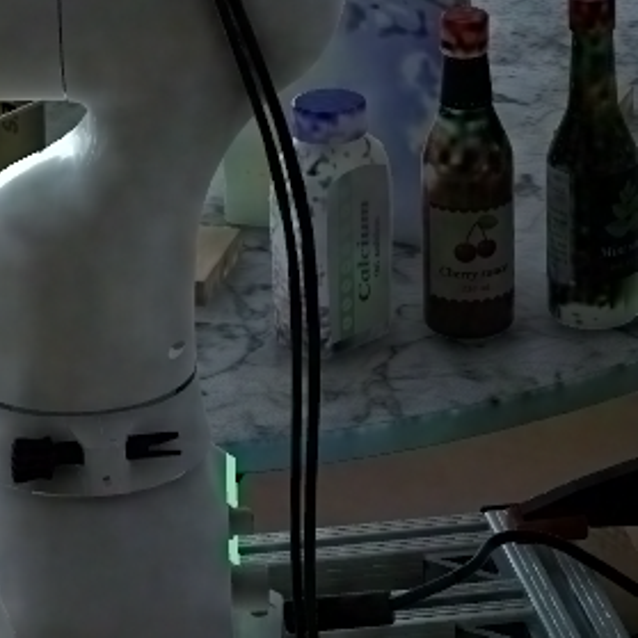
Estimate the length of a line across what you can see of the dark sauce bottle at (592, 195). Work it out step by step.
True size ≈ 16.2 cm
Opposite edges: (592, 34), (592, 329)
Apparent size = 329 − 34 = 295 px
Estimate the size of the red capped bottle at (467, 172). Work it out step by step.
True size ≈ 15.6 cm
Opposite edges: (467, 57), (467, 340)
Apparent size = 340 − 57 = 283 px
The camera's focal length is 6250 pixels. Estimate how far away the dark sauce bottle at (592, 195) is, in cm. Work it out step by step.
Depth = focal length × true size ÷ apparent size = 6250 × 16.2 ÷ 295 = 343.2 cm
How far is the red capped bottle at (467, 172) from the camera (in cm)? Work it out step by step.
Depth = focal length × true size ÷ apparent size = 6250 × 15.6 ÷ 283 = 344.5 cm
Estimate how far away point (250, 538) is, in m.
3.082
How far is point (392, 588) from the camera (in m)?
3.078
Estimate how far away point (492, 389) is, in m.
3.254
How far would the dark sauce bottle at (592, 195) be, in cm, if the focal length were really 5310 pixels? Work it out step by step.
Depth = focal length × true size ÷ apparent size = 5310 × 16.2 ÷ 295 = 291.6 cm
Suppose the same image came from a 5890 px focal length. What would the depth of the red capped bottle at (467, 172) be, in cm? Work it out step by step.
Depth = focal length × true size ÷ apparent size = 5890 × 15.6 ÷ 283 = 324.7 cm
